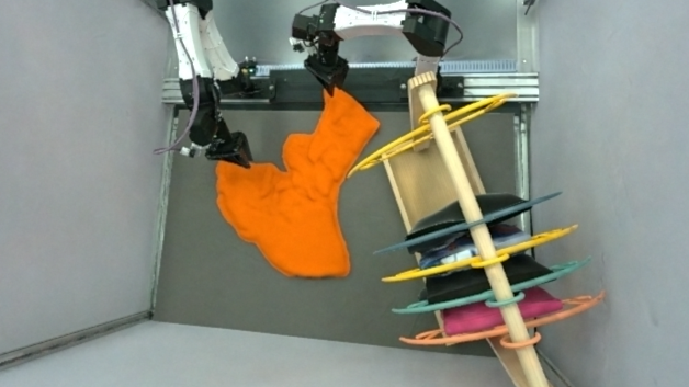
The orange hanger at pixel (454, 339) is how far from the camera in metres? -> ~0.711 m
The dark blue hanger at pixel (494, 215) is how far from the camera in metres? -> ~0.701 m
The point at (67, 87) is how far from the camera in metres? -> ~1.044 m
